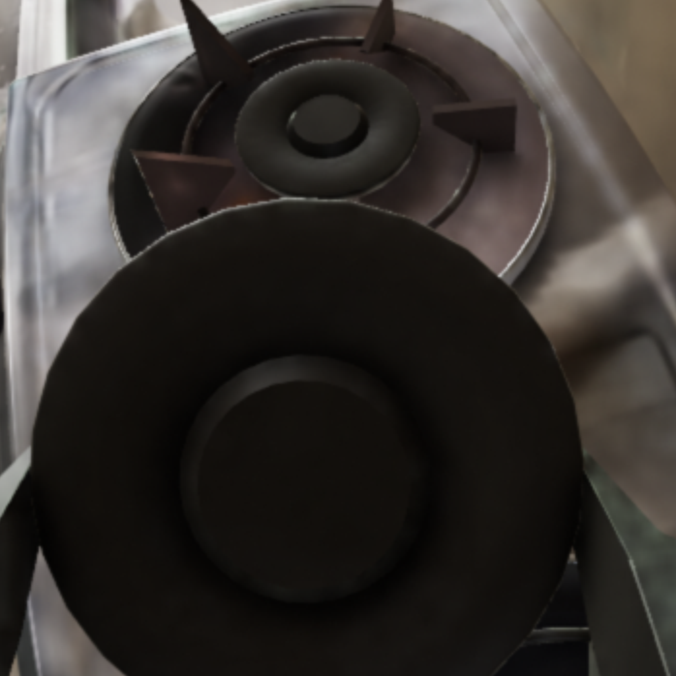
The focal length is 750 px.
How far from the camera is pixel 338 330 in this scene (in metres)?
0.115

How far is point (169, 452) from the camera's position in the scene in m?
0.115

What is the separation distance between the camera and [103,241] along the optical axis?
0.364m

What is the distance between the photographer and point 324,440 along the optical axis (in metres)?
0.111

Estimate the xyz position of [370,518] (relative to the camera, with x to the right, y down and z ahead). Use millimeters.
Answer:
(5, 27, 110)

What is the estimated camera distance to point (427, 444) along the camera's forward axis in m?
0.117

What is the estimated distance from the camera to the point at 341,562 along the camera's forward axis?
0.109m

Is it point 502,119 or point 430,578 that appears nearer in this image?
point 430,578

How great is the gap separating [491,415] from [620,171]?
0.928ft

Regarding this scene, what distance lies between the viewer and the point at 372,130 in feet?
1.122

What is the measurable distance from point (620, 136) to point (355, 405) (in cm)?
31.0

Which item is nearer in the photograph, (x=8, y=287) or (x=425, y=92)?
(x=8, y=287)

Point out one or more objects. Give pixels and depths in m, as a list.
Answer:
- stove grate (479, 121): 0.330 m

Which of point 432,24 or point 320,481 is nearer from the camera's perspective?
point 320,481

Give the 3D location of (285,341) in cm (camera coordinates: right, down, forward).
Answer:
(-0.8, 0.1, 11.6)

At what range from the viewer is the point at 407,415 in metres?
0.116

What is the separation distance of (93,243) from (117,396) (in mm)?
275

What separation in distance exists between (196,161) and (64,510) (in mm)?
230
